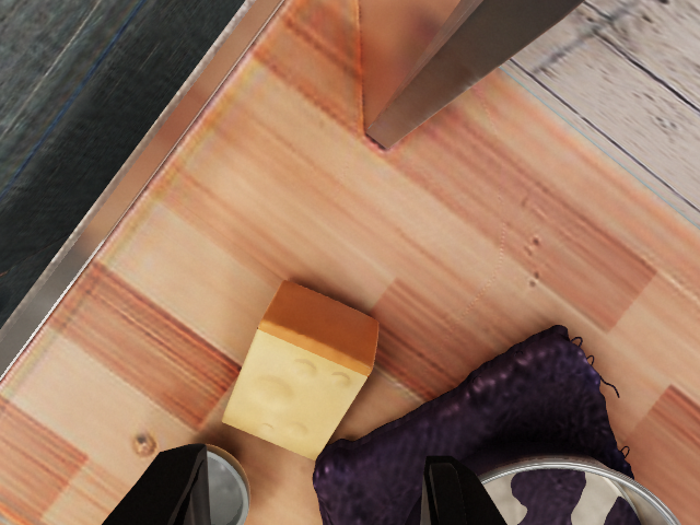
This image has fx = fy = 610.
Query: Which is further into the scene, the cheese block located at (294, 395) or the point at (137, 117)?
Result: point at (137, 117)
Query: Which is further into the scene, the point at (117, 276) or the point at (676, 9)?
Result: point at (117, 276)
Query: What's the length of the vector from the cheese block located at (294, 395) to the point at (676, 9) (centimetres)? A rough figure will do. Number only.
Result: 15
Query: Find out if the point at (582, 226) is farther than 50 centimetres from the camera
Result: No.
